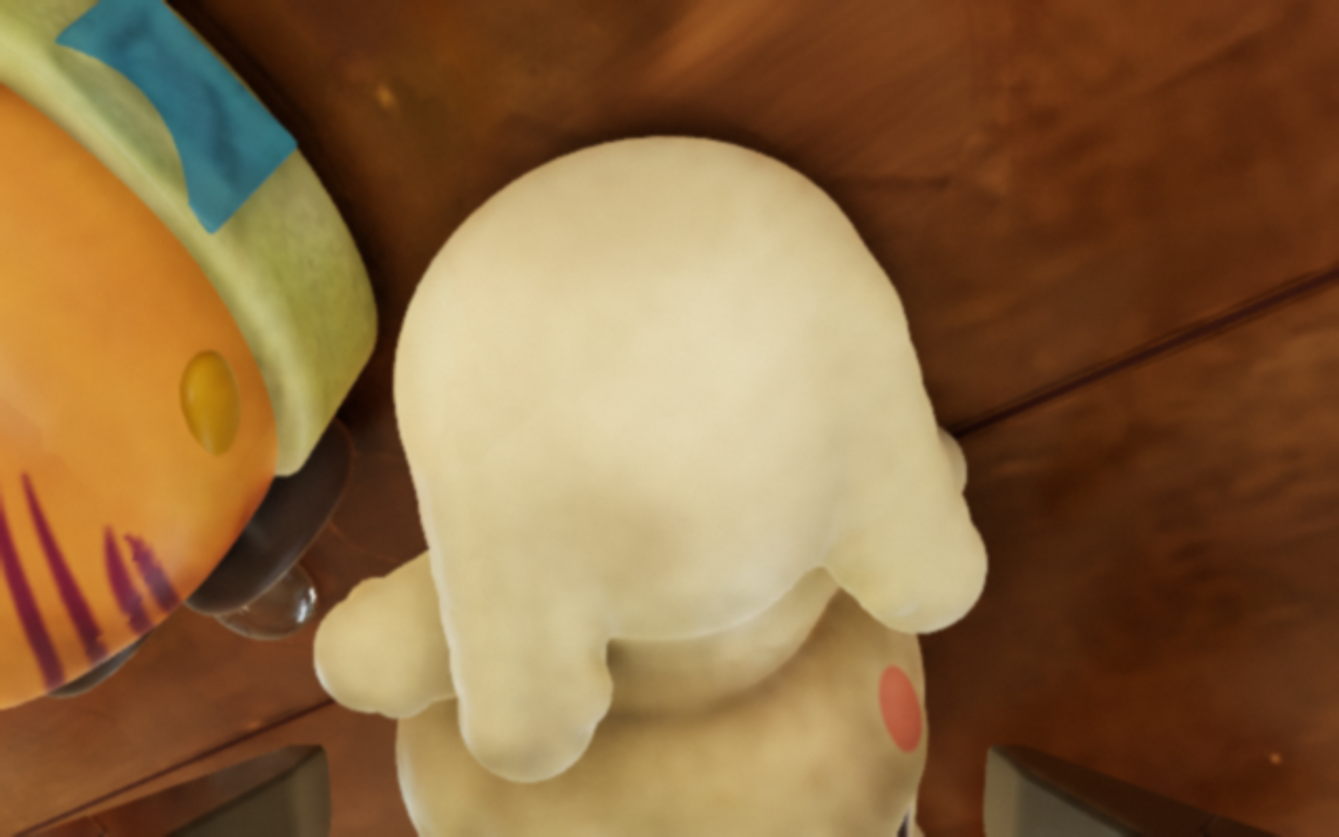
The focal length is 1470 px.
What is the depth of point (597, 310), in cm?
11.7
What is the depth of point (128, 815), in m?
0.130
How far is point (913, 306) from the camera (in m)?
0.155
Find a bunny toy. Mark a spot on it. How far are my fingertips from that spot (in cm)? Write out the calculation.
Where the fingertips would meet: pixel (657, 774), depth ≈ 16.6 cm
Bunny toy: pixel (597, 417), depth ≈ 11.6 cm
Ahead = object depth − fingertip depth = 11.6 − 16.6 = -5.0 cm
Right of the fingertips ≈ -0.4 cm
Down from the fingertips ≈ -4.0 cm
Straight-line distance = √(ahead² + right² + down²) = √((-5.0)² + (-0.4)² + (-4.0)²) = 6.4 cm
